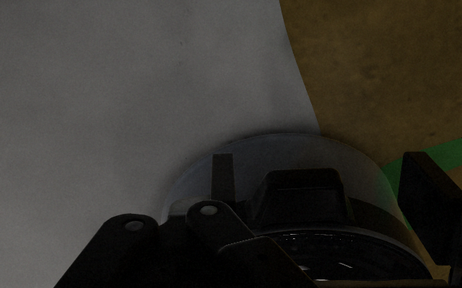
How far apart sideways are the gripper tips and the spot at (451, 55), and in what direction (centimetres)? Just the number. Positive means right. 6.1
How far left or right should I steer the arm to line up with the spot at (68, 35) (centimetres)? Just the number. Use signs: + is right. -9.2
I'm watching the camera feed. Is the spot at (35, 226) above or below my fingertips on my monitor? Below.
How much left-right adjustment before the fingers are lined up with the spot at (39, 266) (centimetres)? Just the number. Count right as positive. -14.2
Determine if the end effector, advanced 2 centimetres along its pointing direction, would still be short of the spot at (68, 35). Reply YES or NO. YES.
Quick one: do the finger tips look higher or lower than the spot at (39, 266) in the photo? Higher.
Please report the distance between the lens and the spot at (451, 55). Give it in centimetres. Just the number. 19.7
